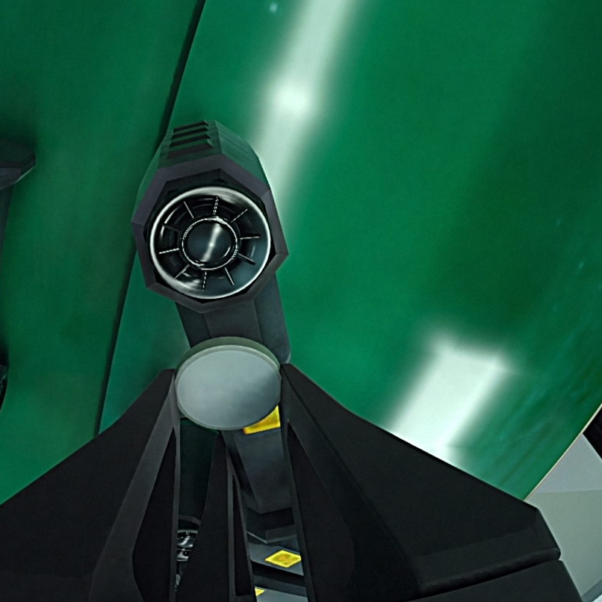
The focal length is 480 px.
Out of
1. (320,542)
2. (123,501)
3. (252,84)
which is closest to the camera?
(123,501)

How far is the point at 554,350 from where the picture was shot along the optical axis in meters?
0.28

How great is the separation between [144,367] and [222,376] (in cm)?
13.3

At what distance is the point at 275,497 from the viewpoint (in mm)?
174

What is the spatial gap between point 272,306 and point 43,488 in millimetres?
87

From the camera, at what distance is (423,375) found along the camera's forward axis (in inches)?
10.35

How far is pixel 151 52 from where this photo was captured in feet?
0.57

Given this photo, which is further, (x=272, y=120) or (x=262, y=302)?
(x=272, y=120)

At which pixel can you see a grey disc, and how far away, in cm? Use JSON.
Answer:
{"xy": [217, 382], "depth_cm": 11.0}

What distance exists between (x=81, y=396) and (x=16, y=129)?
15.3 centimetres

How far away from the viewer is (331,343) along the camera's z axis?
240 mm

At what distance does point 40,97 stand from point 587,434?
62.9cm

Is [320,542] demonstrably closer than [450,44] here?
Yes

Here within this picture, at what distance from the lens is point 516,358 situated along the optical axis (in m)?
0.27

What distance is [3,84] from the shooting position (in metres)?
0.16

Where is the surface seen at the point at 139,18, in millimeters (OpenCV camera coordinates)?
(-63, -116, 164)

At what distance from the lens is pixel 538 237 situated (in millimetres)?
232

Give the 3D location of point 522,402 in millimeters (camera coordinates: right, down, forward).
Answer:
(149, 68, 295)
